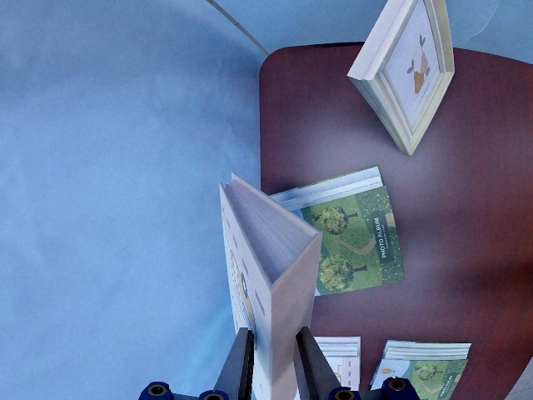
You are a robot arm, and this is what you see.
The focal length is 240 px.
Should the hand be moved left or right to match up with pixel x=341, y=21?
Right.

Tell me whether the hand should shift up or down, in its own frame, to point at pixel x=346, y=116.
Up.

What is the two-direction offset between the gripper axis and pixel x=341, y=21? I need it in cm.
Right 9.1 centimetres, then up 31.1 centimetres.

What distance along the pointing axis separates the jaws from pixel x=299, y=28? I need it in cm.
14.3 centimetres.

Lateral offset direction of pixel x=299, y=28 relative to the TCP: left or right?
Right.

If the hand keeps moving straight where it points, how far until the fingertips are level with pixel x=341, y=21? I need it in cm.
11.1 centimetres.

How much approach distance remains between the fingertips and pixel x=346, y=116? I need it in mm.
196 millimetres.

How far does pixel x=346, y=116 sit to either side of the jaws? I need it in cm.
Right 11.1 centimetres.

